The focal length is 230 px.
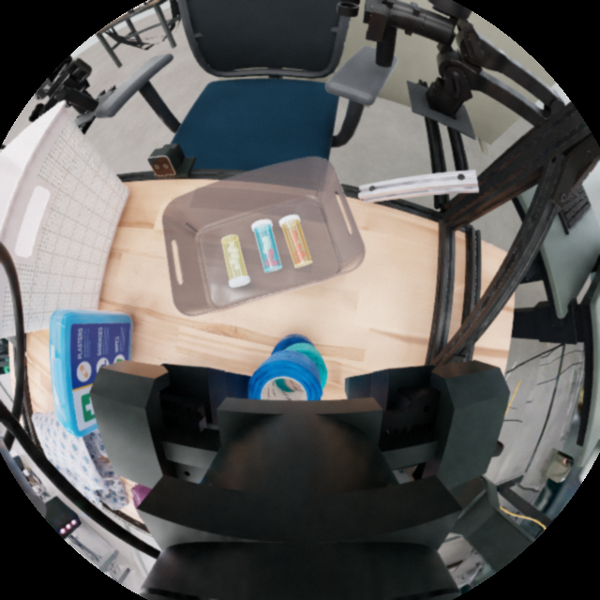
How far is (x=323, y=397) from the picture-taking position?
283 mm

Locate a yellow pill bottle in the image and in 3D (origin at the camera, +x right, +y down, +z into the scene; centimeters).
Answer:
[229, 242], at (-8.7, -7.1, 27.1)

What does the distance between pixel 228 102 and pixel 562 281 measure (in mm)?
996

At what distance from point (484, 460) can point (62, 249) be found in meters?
0.438

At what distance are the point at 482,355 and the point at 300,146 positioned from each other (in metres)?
0.608

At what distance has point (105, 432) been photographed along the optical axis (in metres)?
0.062

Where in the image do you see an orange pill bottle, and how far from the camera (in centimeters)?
(301, 261), 27.0 centimeters

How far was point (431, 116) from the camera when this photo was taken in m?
0.290

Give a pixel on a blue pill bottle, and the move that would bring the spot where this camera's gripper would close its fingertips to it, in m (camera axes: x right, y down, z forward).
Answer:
(263, 238), offset (-0.043, -0.134, 0.107)

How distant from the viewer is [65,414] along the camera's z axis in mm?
144

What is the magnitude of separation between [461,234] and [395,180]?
0.505ft

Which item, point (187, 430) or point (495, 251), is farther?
point (495, 251)

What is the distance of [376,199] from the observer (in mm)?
283

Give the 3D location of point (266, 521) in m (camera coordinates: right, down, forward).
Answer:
(-0.005, 0.031, 0.021)

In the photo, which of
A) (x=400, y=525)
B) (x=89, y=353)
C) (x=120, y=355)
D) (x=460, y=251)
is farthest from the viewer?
(x=460, y=251)

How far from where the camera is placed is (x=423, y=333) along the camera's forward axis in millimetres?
289

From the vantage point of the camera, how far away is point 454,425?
6.3 centimetres

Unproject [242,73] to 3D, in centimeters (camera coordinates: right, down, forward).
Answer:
(-19.9, -77.9, 50.8)

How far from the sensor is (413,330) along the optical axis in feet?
0.949

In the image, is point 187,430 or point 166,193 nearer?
point 187,430
